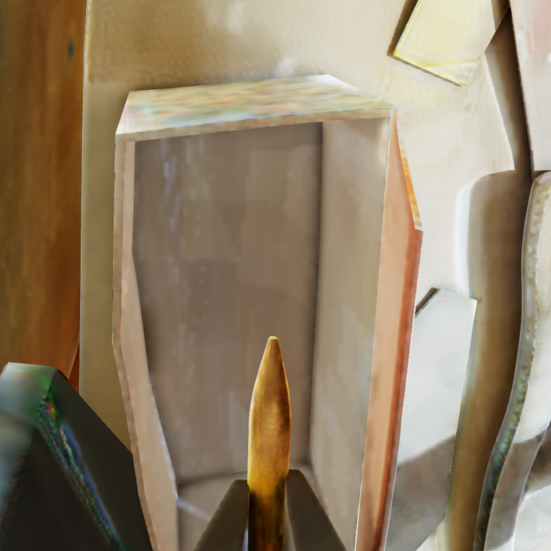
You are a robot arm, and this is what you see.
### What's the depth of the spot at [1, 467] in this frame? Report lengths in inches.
Maybe 6.4 inches.

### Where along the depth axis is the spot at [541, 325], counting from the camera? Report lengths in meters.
It's about 0.231 meters away.

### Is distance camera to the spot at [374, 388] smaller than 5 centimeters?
no

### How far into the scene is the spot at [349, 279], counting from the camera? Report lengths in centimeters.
Somewhere near 17.2 centimeters.

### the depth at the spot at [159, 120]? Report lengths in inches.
The spot at [159, 120] sits about 4.9 inches away.

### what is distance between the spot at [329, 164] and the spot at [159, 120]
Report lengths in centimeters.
~7.3 centimeters

